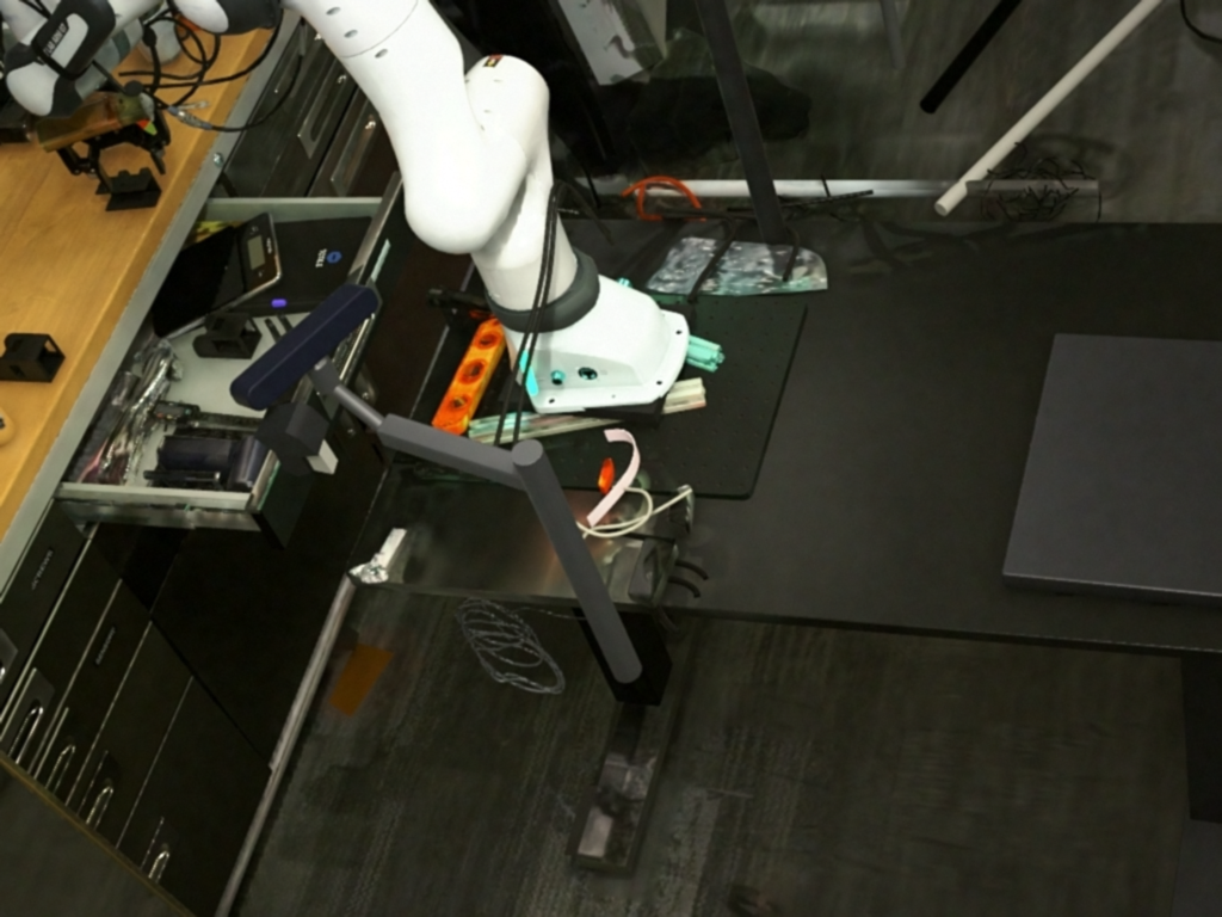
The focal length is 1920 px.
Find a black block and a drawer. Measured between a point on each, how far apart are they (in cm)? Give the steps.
Black block: at (39, 364), depth: about 239.0 cm
Drawer: at (118, 633), depth: about 251.9 cm
Offset in the image plane: about 35.2 cm
Depth offset = 251.9 - 239.0 = 12.9 cm
Distance = sqrt(offset in the image plane^2 + depth offset^2) = sqrt(35.2^2 + 12.9^2) = 37.5 cm
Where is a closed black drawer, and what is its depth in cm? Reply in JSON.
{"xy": [36, 595], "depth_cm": 236.9}
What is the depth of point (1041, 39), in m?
3.75
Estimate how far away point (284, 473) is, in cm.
234.4
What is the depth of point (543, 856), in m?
2.90
